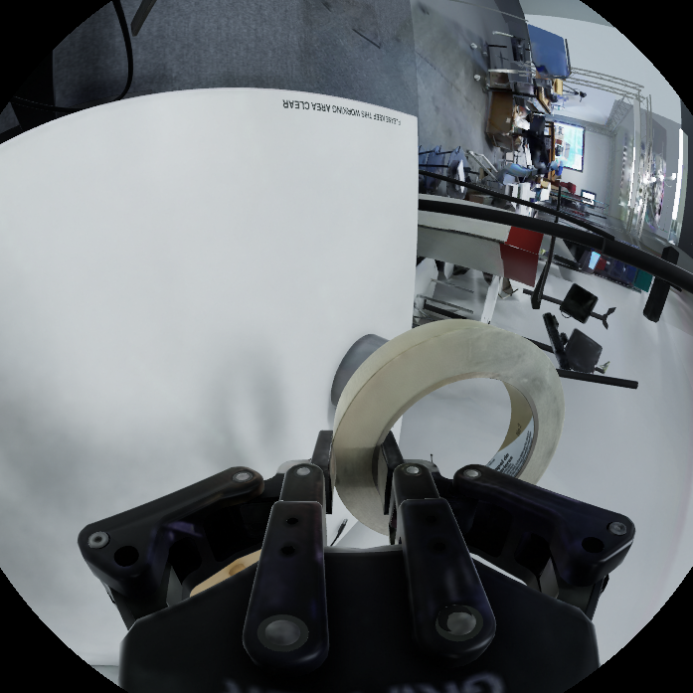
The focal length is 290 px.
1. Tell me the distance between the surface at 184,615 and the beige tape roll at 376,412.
About 91 mm
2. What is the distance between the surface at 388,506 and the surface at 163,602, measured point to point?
About 78 mm
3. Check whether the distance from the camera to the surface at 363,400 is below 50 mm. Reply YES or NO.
NO
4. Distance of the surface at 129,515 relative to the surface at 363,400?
About 86 mm
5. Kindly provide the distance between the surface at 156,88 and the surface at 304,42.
About 646 mm
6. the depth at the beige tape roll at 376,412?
About 106 mm
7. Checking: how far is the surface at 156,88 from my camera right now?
About 432 mm
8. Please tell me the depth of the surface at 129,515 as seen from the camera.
About 47 mm
